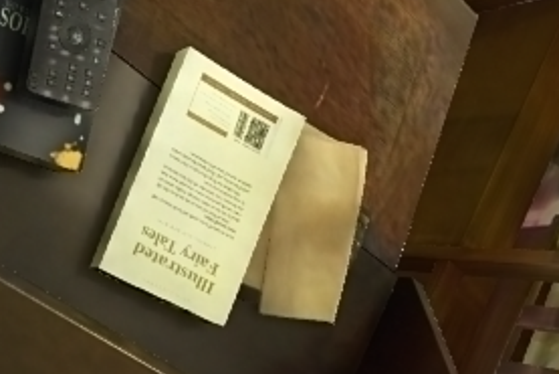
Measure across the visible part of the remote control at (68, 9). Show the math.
Physical size ≈ 6.2 cm
Endpoints: (32, 2), (114, 18)
Size in pixels = √((114 - 32)² + (18 - 2)²) = 84 px
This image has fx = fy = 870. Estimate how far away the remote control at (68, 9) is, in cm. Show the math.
Distance = focal length · physical size / size in pixels = 870 · 6.2 / 84 = 64.2 cm
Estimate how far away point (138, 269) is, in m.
0.706
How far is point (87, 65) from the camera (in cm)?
63.6
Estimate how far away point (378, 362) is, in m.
0.846
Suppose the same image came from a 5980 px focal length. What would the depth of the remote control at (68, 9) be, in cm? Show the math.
Distance = focal length · physical size / size in pixels = 5980 · 6.2 / 84 = 441.4 cm
